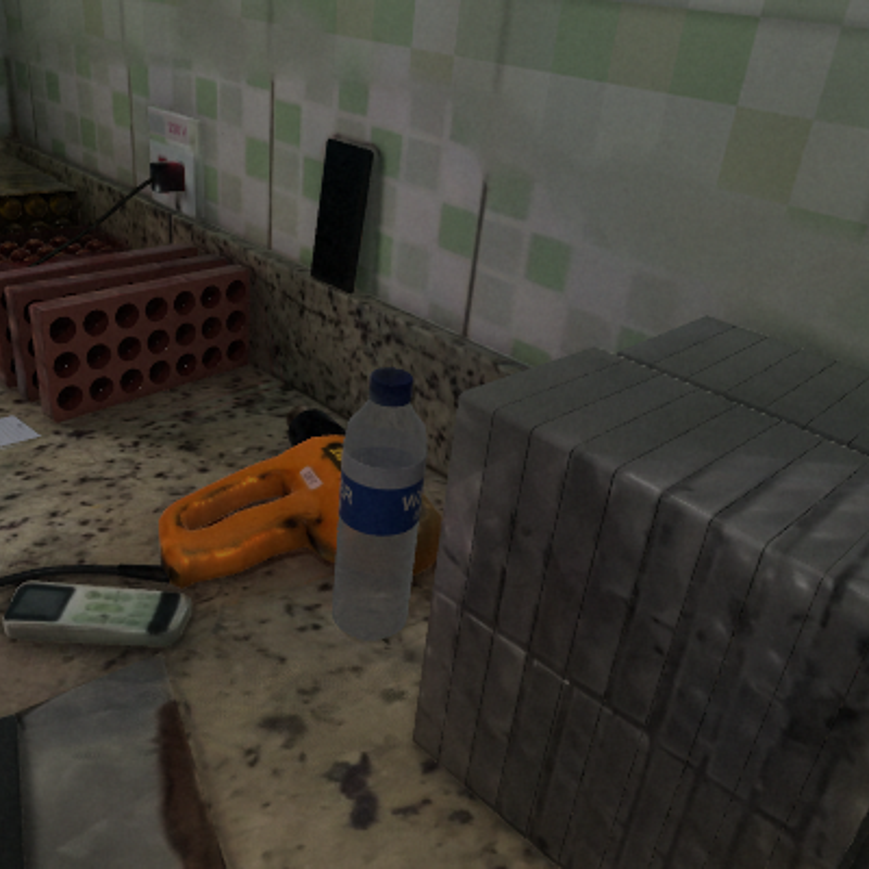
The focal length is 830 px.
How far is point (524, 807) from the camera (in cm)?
51.4
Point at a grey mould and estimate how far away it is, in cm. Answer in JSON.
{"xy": [691, 668], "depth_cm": 39.7}
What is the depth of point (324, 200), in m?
0.938
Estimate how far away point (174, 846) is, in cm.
49.2
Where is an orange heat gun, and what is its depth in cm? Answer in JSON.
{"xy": [305, 489], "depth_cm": 77.2}
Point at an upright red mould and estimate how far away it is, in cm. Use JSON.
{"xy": [205, 322], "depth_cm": 105.4}
